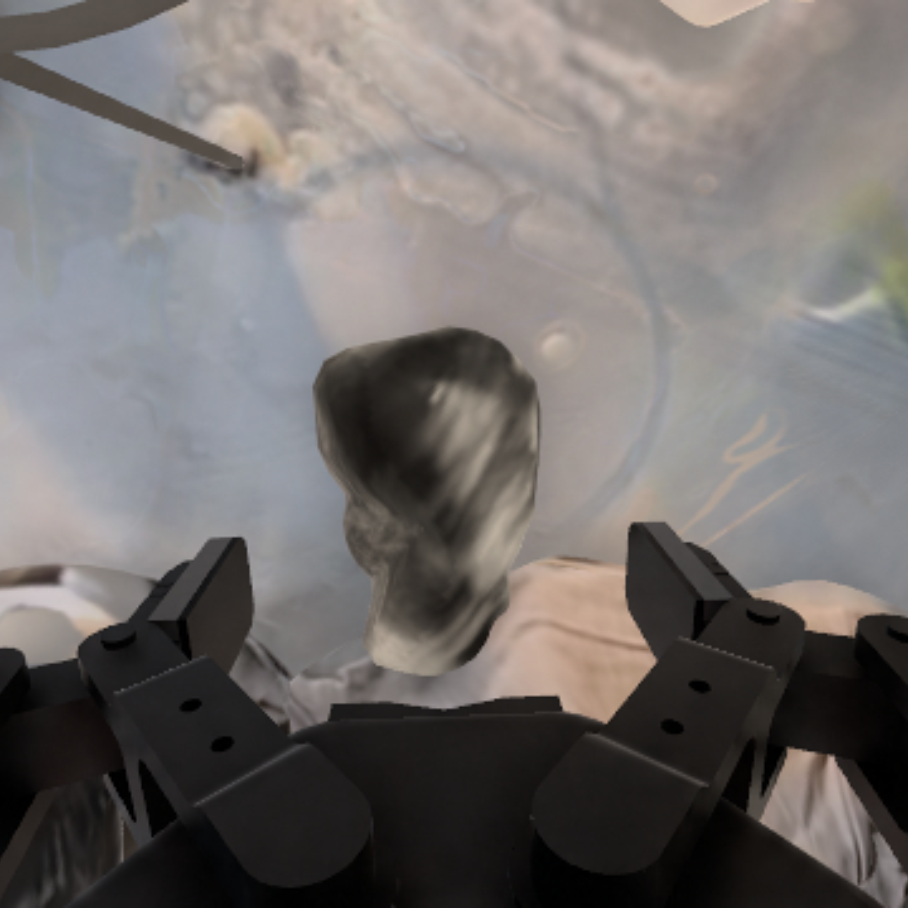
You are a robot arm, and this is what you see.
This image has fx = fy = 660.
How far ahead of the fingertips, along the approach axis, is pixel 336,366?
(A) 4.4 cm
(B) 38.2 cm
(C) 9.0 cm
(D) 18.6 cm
(C)
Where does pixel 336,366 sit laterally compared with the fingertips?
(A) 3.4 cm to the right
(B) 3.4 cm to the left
(B)
